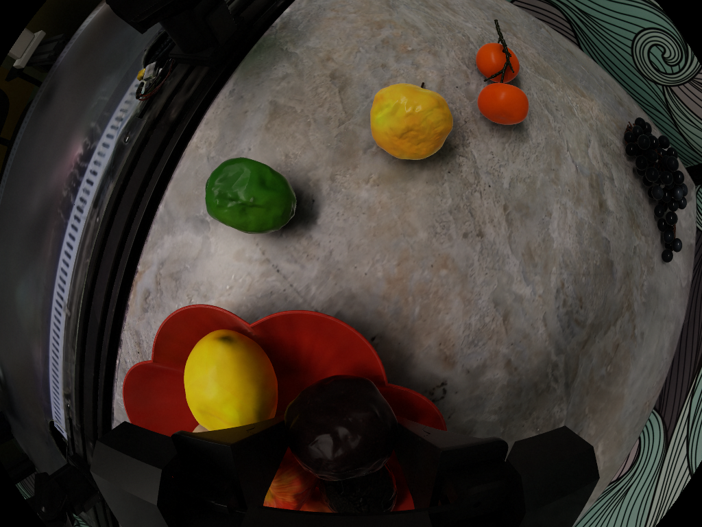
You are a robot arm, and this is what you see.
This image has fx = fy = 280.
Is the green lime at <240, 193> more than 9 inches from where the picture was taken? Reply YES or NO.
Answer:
NO
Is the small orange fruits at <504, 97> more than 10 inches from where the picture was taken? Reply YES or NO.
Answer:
NO
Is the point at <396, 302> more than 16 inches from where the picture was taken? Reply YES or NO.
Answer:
NO
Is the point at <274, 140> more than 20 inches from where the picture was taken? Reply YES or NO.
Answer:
NO
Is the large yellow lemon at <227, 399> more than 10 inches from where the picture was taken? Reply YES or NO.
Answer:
NO
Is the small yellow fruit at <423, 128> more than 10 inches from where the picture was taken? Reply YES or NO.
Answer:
NO
